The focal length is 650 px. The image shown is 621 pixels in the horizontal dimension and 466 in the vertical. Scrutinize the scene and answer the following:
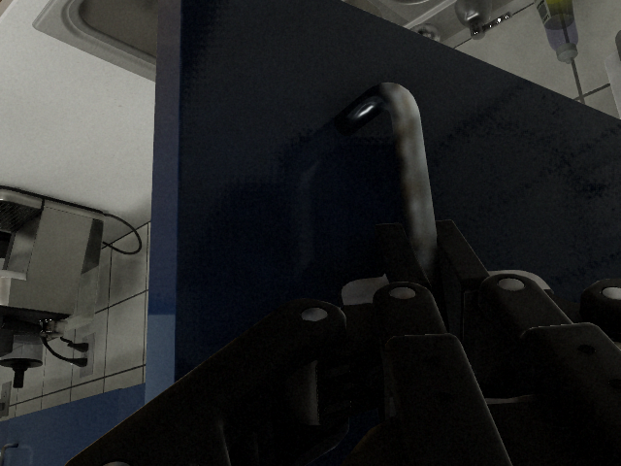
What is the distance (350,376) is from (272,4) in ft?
0.403

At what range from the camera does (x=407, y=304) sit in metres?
0.120

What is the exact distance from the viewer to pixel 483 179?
0.733 ft

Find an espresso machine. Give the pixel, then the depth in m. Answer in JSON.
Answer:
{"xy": [65, 248], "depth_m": 1.620}

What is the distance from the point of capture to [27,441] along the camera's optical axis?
1.207m

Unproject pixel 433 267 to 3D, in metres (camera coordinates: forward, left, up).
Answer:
(0.151, -0.029, -0.008)

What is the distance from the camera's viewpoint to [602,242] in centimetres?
25.2

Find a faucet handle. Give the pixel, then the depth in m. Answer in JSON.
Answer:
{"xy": [477, 28], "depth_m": 1.022}

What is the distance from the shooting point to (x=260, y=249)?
162 millimetres

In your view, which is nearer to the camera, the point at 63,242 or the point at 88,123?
the point at 88,123

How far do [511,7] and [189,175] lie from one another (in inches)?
41.39

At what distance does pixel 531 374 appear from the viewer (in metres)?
0.103

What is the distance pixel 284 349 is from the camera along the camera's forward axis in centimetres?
10.9

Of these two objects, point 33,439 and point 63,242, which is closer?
point 33,439

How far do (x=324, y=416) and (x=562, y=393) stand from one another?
0.148 feet

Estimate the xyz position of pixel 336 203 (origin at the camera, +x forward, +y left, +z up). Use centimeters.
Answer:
(18.1, -0.7, 0.8)

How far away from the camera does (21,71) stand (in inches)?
45.59

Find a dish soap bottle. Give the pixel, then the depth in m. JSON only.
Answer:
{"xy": [553, 14], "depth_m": 0.962}

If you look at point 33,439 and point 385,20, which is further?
point 33,439

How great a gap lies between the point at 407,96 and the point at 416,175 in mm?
23
